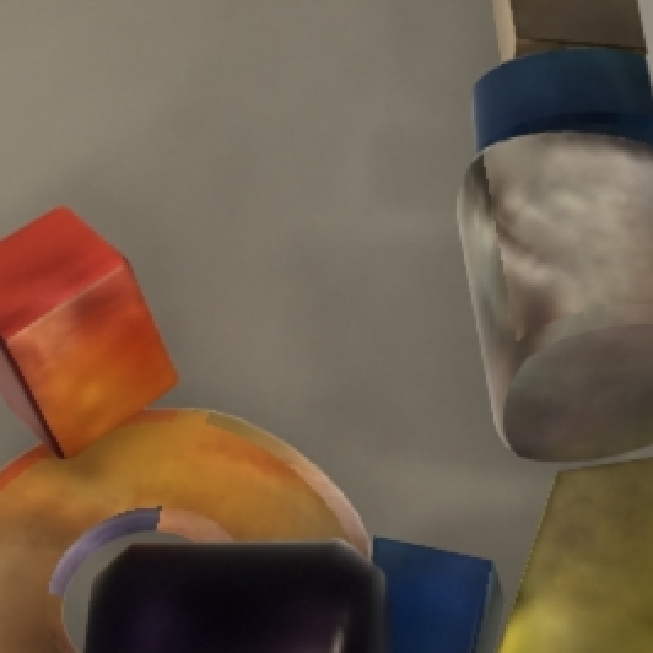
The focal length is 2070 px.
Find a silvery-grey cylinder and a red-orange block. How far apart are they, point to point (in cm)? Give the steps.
Silvery-grey cylinder: at (637, 337), depth ~ 36.1 cm
Red-orange block: at (67, 374), depth ~ 37.3 cm
Difference across the image ~ 10.2 cm
Depth difference = 37.3 - 36.1 = 1.2 cm
Straight-line distance = sqrt(difference across the image**2 + depth difference**2) = sqrt(10.2**2 + 1.2**2) = 10.3 cm
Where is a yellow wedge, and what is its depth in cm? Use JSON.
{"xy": [587, 612], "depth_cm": 35.4}
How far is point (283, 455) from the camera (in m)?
0.39
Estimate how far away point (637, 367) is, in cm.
36.9
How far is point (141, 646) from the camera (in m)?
0.31
